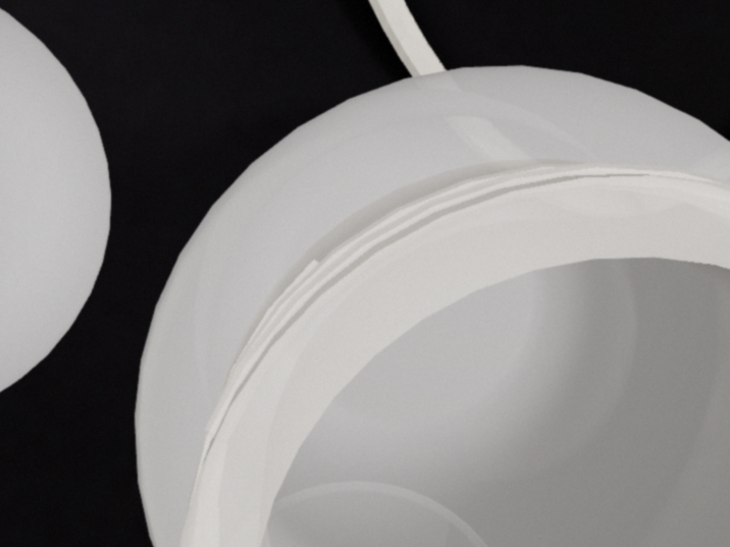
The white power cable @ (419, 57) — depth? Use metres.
0.134 metres

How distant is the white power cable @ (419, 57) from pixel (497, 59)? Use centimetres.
1.2 centimetres

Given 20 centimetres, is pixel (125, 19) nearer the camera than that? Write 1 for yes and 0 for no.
1

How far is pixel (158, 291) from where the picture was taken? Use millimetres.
142 millimetres

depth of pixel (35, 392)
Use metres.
0.143 metres

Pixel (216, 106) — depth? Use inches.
5.5 inches

